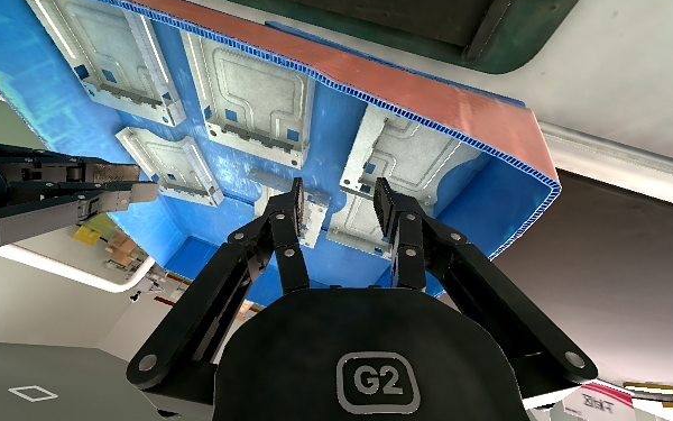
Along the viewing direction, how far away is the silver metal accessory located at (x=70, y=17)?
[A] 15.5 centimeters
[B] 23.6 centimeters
B

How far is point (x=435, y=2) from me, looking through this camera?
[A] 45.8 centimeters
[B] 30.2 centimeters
B

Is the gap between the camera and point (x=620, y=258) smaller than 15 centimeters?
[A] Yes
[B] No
B

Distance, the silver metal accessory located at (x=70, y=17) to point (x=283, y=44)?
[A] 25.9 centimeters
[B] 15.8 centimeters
A

